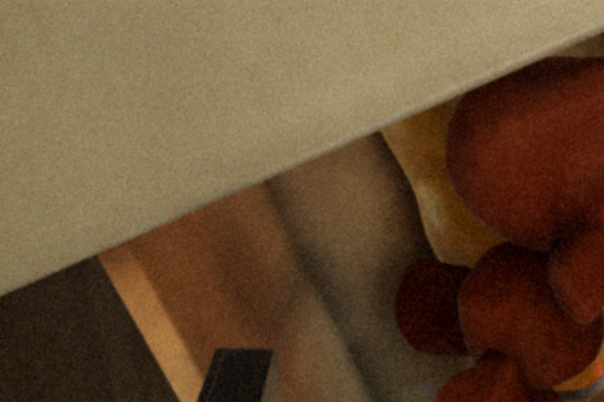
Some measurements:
the plush toy at x=557, y=116 L/R of the jaws: Right
claw tip to the surface at x=137, y=288 distance: 51 millimetres
wrist-cam fingertip alignment to the surface at x=563, y=158: 15 millimetres right, 22 millimetres up
sideways offset of the surface at x=257, y=268 from fingertips: 39 millimetres left
distance camera to the plush toy at x=557, y=116: 137 millimetres
